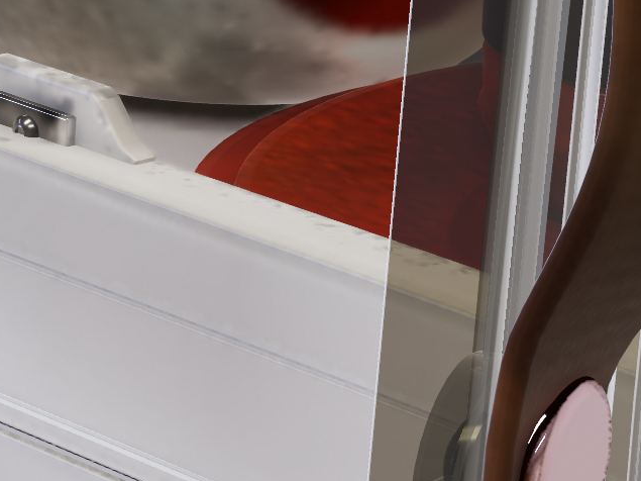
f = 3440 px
1. Compared to the point at [612, 49], how much farther from the lens is the point at [141, 460] (centimetres)? Number only.
30.1
2. Compared to the point at [109, 447], how much farther from the lens is the point at [180, 25] (centimetres)? Number only.
14.4
3. Compared to the point at [13, 284], how much farther from the lens is the point at [329, 148] (centimetres)? Number only.
8.4
